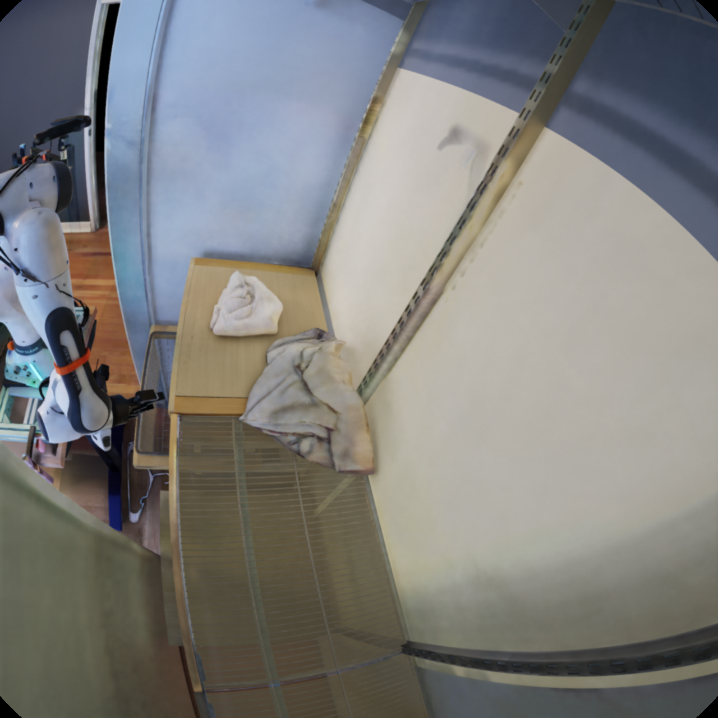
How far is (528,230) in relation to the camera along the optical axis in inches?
14.88

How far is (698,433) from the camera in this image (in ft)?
0.600

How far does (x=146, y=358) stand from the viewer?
1.112 m

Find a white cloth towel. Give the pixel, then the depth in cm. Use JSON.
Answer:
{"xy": [235, 301], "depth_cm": 89.1}

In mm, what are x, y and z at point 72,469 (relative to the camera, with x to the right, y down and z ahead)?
(-1491, 576, 1253)

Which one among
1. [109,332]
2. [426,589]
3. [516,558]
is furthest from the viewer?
[109,332]

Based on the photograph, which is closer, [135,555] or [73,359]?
[73,359]

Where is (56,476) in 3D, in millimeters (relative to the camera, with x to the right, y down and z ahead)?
(-1569, 609, 1189)

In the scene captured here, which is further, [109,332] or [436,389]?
[109,332]

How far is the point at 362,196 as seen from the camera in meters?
0.891

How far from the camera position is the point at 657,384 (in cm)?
22.8

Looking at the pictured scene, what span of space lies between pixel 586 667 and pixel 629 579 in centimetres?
11.4

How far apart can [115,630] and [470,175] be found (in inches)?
46.51

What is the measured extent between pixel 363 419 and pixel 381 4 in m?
1.066

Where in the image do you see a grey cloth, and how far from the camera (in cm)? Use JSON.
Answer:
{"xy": [293, 377], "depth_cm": 78.1}

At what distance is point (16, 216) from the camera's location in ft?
0.983

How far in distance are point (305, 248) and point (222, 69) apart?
2.296ft

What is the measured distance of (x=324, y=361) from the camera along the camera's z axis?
801 mm

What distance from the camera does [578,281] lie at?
31.5 centimetres
